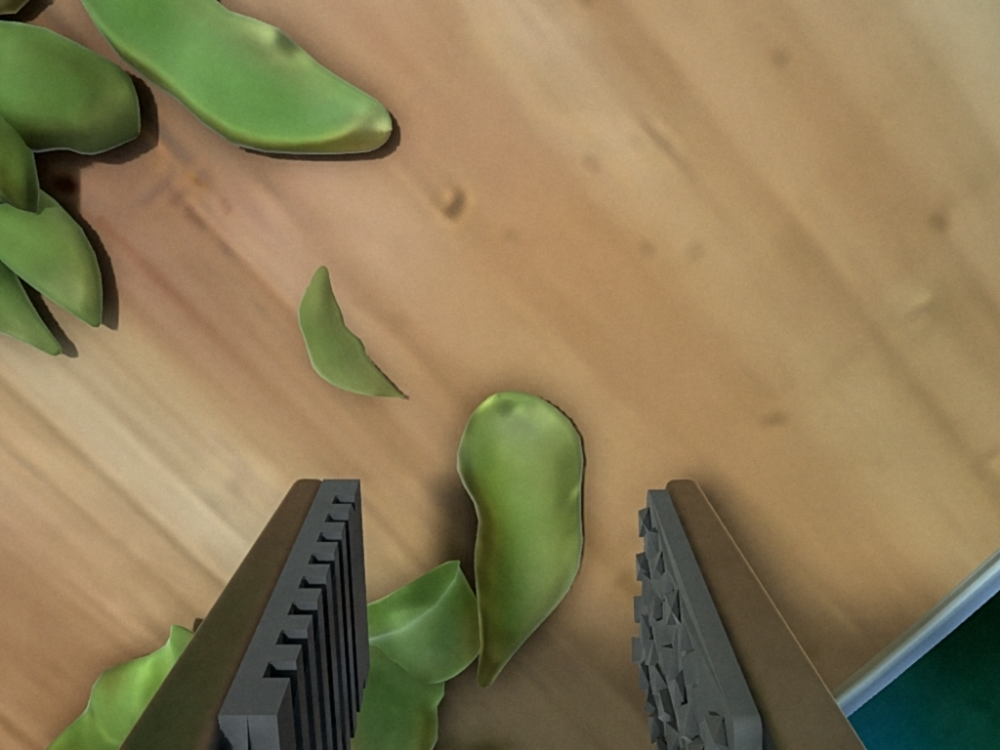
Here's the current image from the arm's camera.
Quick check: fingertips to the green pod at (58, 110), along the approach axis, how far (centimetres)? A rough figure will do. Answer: 3 cm
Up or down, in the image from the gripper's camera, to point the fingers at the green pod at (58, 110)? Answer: Up
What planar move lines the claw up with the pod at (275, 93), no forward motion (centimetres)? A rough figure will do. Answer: 3 cm to the left, then 5 cm up
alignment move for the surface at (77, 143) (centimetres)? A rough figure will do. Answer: 6 cm to the left, then 5 cm up
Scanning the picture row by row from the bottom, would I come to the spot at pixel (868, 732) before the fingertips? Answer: Yes
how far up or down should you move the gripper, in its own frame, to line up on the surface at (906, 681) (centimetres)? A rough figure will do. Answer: 9 cm down
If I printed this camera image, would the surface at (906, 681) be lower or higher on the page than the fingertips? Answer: Lower
